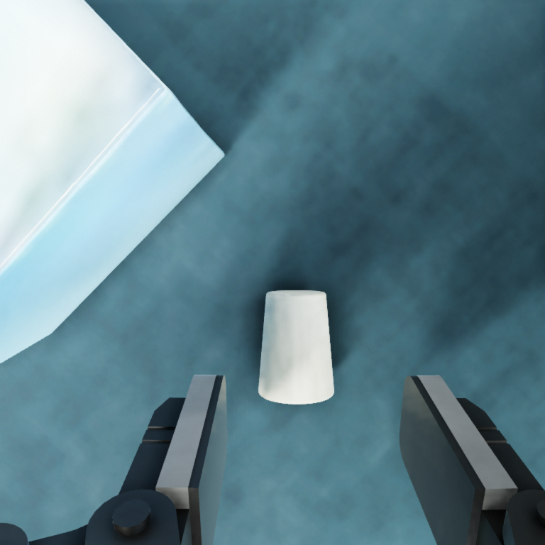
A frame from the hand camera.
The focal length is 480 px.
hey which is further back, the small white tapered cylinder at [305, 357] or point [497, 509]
the small white tapered cylinder at [305, 357]
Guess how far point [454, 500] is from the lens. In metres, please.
about 0.081 m
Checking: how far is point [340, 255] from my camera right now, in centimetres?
about 13.5 cm
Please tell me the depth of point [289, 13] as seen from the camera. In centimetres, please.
about 12.6 cm
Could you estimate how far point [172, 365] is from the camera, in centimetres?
about 13.9 cm
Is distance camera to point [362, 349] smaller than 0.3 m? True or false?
true
